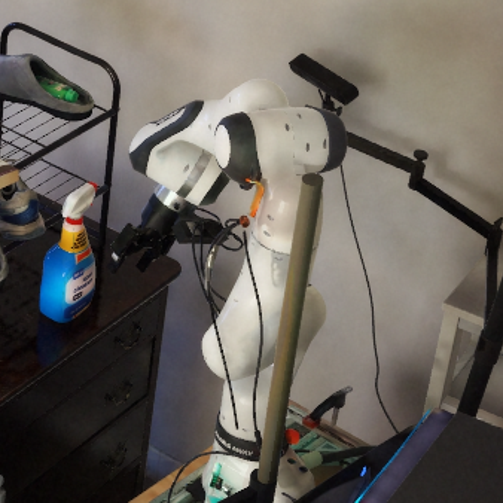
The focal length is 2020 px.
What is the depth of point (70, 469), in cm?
401.1
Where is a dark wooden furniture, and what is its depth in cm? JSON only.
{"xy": [76, 421], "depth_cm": 396.0}
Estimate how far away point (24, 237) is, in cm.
378.5
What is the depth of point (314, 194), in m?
2.763
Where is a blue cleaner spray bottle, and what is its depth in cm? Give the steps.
Position in the image: (60, 279)
Edge pixels: (43, 268), (95, 274)
Span in the image = √((95 - 43)² + (274 - 268)²) = 52 px
Physical span ≈ 10.3 cm
Depth = focal length · physical span / span in the image = 2020 · 10.3 / 52 = 400.1 cm
